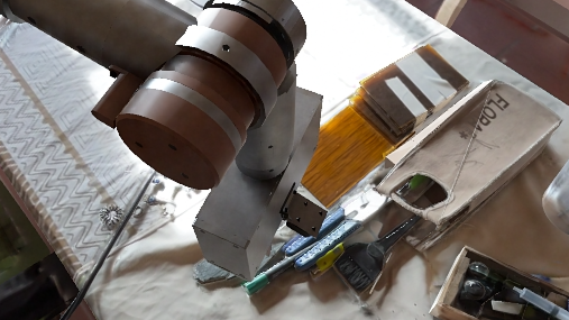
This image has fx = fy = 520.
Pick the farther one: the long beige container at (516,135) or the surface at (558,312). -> the long beige container at (516,135)
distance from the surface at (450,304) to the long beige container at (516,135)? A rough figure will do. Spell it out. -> twenty-six centimetres
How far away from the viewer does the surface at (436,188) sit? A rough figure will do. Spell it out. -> eighty-two centimetres
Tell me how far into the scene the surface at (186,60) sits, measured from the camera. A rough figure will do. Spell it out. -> twenty-four centimetres
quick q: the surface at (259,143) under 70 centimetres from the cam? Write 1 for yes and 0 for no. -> 1
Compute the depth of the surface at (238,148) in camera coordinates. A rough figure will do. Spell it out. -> twenty-four centimetres
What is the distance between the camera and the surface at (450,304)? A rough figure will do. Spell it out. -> seventy centimetres
